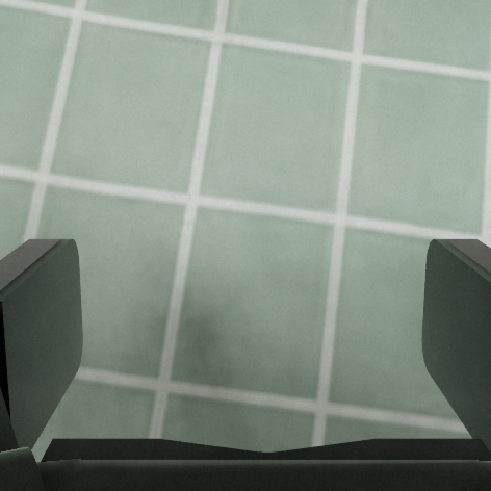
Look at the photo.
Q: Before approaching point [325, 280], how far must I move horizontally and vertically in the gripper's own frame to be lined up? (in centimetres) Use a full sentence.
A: In gripper coordinates, pointing the fingers straight at point [325, 280] calls for a shift of 1.9 centimetres right and 1.4 centimetres down.
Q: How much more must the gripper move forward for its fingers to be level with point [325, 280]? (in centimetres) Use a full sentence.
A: Depth-wise, along the approach, point [325, 280] lies in front of the fingers by 6.6 centimetres.
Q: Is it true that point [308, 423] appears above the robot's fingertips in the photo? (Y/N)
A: N.
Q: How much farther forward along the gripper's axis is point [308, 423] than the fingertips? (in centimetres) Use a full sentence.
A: Along the tool axis, point [308, 423] sits beyond the tool tip by 5.0 centimetres.
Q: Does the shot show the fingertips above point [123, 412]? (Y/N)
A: Y.
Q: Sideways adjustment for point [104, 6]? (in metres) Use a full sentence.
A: Centering the tool tip on point [104, 6] calls for a sideways translation of 0.040 metres left.
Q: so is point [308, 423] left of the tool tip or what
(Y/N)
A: N
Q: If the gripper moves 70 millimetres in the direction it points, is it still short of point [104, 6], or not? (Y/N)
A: Y
